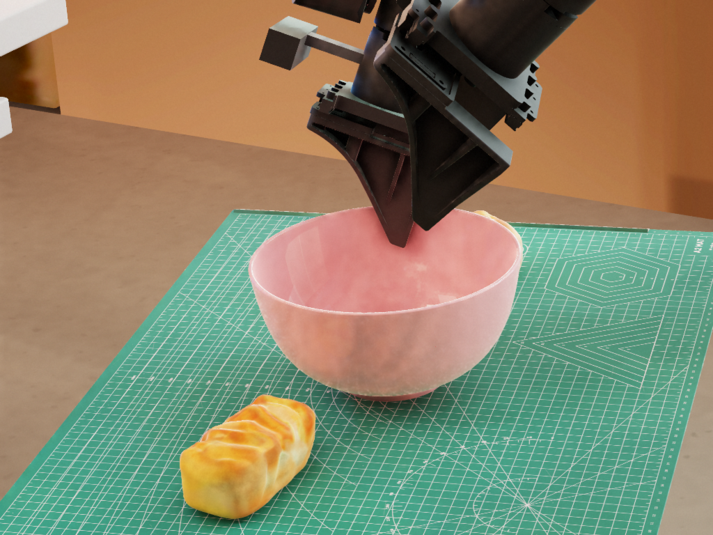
At what distance from the camera does the pink bowl near (422, 297) appear, in m? Roughly is fine. Just the number.
Answer: 1.7
I want the depth gap: how far behind point (410, 138) is point (642, 315), in m? Roughly is fine. Just the number.
Answer: 0.4
What distance is there between point (678, 523) and point (582, 460), in m? Roughly is fine. Just the number.
Answer: 1.4
